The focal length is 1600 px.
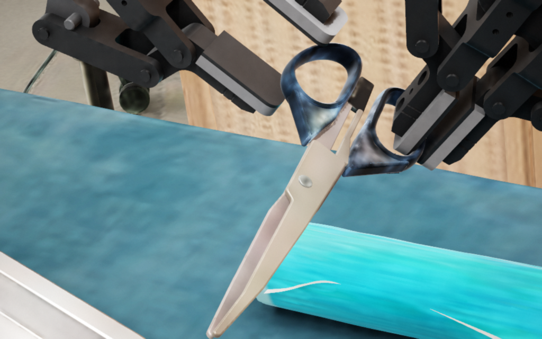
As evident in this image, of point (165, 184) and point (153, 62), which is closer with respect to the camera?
point (153, 62)

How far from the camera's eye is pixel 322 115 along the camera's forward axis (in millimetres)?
619

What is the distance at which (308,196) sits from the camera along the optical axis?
23.09 inches

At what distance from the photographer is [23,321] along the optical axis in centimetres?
85.8

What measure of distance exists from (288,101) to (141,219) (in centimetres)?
34.1

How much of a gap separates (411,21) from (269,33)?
3.972ft

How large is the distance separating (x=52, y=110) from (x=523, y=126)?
26.11 inches

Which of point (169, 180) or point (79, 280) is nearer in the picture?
point (79, 280)

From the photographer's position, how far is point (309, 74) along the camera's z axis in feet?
5.877

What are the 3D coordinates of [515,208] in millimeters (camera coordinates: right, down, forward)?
(139, 22, 908)

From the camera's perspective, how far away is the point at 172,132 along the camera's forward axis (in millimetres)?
1046

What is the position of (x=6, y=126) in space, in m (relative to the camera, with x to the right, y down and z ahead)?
(-0.179, -0.029, 1.084)

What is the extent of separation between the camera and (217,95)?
191.2 centimetres

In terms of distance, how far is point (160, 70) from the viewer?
658mm

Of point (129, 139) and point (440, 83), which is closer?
point (440, 83)

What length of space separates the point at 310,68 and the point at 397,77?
123 mm

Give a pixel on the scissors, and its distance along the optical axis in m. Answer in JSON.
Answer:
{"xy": [253, 269], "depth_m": 0.550}

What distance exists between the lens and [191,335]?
83.4 centimetres
